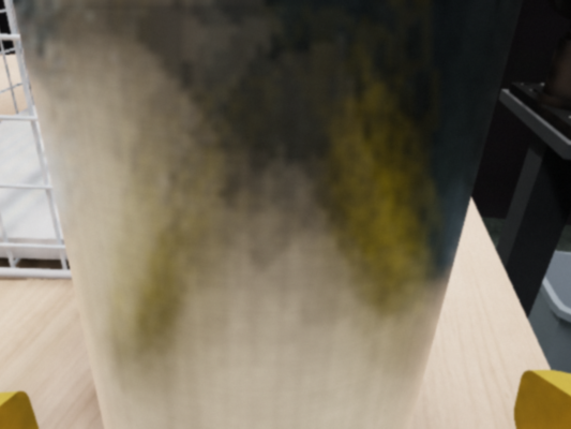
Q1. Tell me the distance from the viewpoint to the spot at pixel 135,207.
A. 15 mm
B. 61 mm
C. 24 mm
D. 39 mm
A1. B.

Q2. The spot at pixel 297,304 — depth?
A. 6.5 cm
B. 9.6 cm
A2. A.

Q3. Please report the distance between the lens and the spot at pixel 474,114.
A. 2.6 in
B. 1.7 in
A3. A.

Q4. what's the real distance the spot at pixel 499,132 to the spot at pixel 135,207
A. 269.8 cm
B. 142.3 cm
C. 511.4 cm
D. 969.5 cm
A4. B.

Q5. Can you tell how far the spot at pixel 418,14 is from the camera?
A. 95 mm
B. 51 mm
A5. B.

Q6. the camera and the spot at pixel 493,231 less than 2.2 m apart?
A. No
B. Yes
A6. B.

